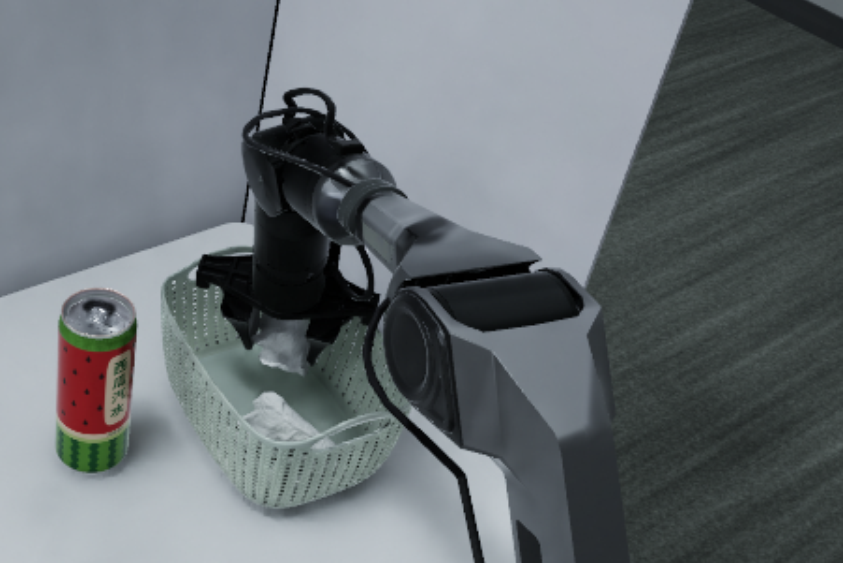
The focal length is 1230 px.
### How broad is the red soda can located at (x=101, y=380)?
5.6 centimeters

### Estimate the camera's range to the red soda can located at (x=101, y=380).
88.7 centimeters

